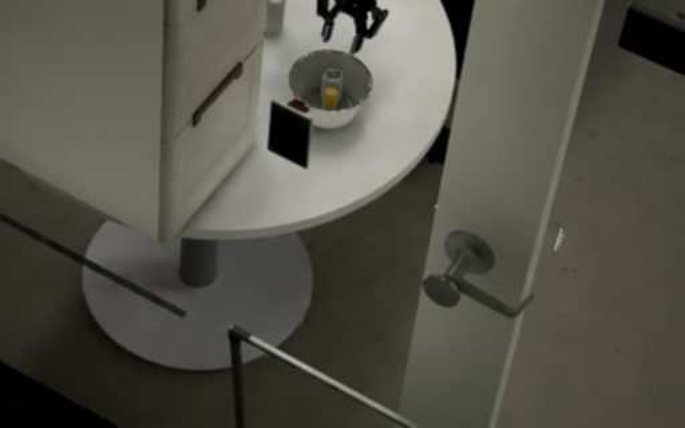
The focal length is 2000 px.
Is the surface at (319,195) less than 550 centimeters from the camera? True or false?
true

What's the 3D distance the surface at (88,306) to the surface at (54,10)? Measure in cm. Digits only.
121

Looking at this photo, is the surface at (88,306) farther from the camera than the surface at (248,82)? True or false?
true

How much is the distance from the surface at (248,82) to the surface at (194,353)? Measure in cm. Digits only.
92

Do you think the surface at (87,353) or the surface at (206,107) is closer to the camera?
surface at (206,107)

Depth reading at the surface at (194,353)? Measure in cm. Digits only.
417

